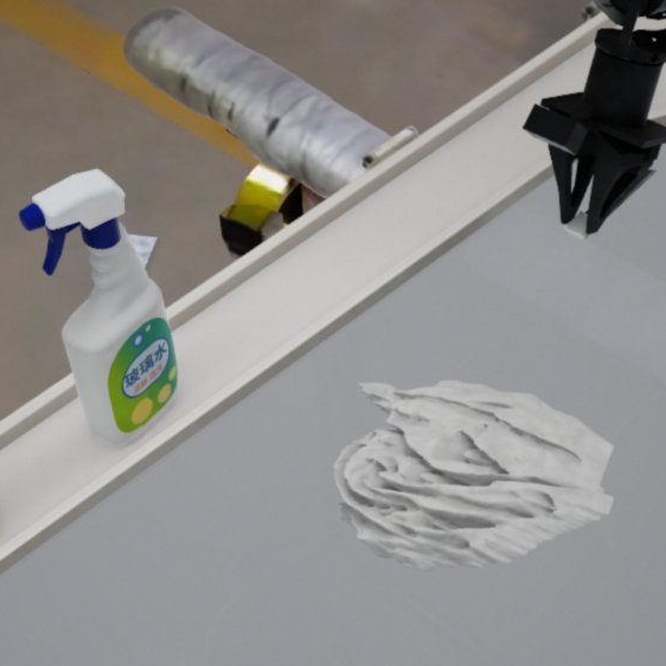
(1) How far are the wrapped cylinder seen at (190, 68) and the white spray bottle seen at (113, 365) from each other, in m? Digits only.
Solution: 0.56
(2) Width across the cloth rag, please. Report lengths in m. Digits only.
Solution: 0.22
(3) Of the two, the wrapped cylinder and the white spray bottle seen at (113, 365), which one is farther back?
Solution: wrapped cylinder
